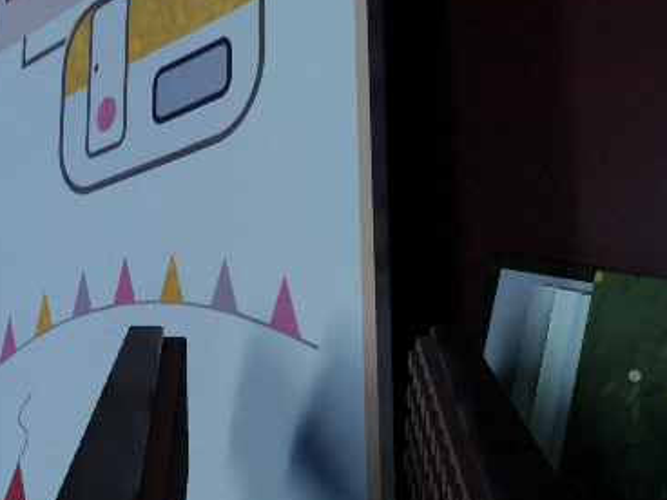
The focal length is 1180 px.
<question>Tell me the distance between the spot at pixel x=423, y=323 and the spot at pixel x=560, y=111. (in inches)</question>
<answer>Around 1.7 in</answer>
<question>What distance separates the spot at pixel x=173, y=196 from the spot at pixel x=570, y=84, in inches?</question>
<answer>Around 2.8 in</answer>
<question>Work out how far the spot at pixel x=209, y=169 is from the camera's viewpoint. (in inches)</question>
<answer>Around 7.9 in</answer>
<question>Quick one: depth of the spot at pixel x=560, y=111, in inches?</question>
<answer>Around 7.8 in</answer>
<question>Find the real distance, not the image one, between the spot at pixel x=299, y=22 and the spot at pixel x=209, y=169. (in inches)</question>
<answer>Around 1.2 in</answer>
